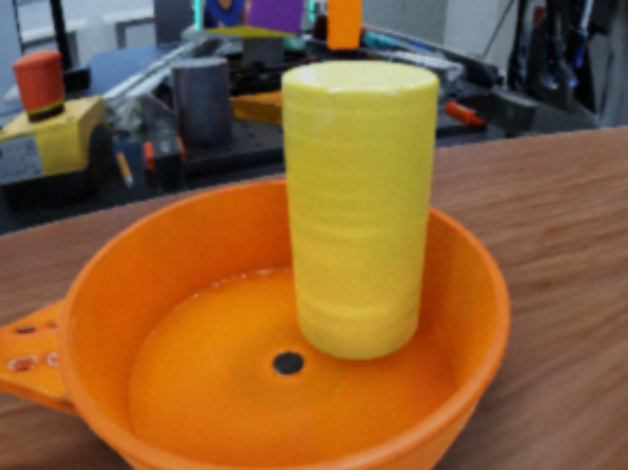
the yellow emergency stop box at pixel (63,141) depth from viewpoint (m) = 0.27
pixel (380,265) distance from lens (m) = 0.09
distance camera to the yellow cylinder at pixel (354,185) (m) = 0.08
